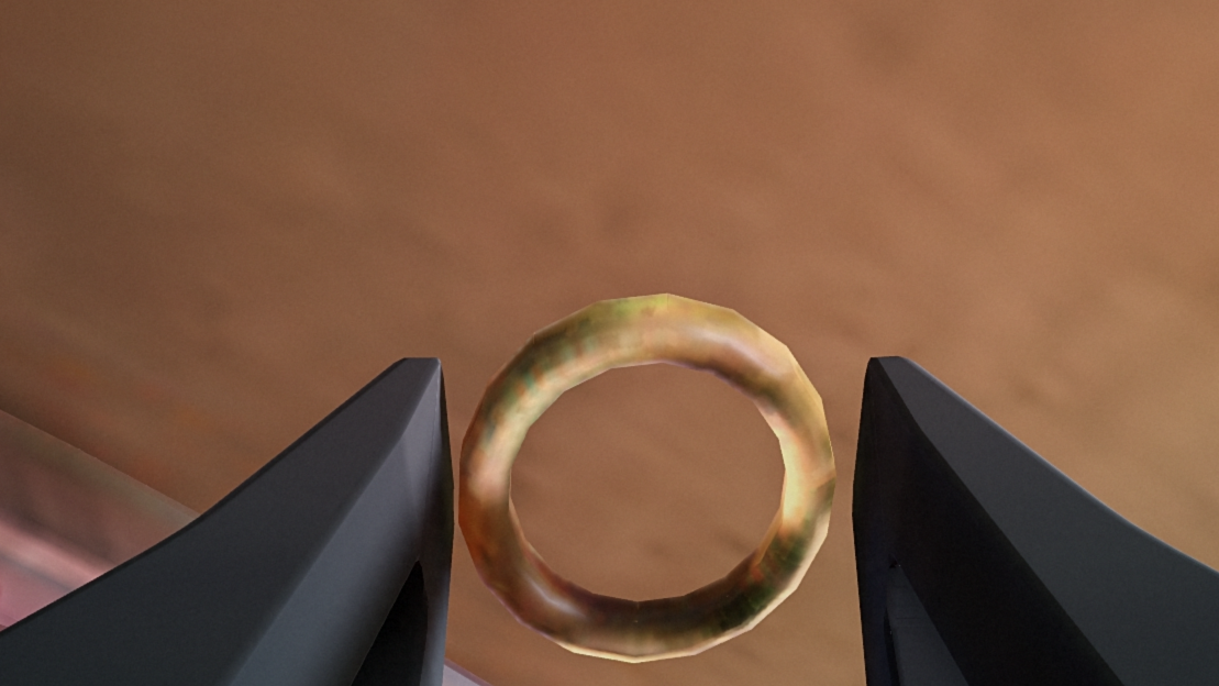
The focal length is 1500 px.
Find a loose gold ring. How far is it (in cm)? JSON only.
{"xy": [554, 352], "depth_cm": 9.8}
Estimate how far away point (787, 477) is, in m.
0.107
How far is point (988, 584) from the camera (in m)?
0.071
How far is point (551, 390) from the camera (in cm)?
9.9
